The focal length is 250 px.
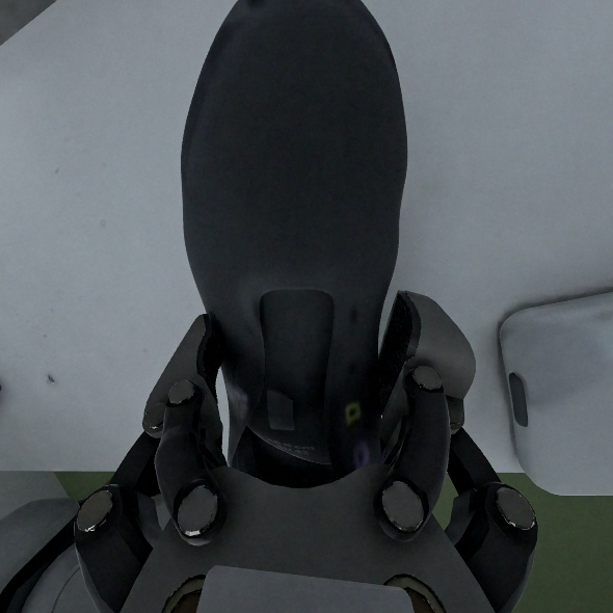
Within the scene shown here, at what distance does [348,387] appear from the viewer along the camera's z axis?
0.09 metres

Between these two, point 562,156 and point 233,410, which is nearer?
point 233,410

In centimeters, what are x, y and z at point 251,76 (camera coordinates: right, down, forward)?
(-1.6, -6.4, 6.6)

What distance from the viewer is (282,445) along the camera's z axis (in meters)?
0.13

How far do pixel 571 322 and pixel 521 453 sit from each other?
0.412ft

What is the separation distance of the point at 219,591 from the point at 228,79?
0.12 metres

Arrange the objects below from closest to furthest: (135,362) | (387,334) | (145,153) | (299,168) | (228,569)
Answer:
(228,569), (299,168), (387,334), (145,153), (135,362)

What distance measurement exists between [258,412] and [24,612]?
588 millimetres

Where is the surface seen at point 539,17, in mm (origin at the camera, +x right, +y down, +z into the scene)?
(139, -174, 151)

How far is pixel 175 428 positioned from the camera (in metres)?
0.07

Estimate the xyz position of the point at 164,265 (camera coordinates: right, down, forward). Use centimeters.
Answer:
(-14.8, -4.3, 24.9)

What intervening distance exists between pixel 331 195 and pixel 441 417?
6.7 cm

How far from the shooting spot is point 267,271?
8.0 cm

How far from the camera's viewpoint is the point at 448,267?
0.663 ft

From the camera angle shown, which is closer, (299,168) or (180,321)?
(299,168)

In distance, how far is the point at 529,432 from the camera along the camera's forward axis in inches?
8.10

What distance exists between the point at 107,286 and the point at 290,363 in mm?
287

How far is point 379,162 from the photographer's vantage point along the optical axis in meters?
0.08

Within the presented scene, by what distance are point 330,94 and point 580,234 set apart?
0.712 ft

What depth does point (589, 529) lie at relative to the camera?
3.617ft

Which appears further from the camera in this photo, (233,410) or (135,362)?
(135,362)

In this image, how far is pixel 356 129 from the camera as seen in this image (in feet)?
0.23

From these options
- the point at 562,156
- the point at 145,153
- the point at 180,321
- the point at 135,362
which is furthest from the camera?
the point at 135,362
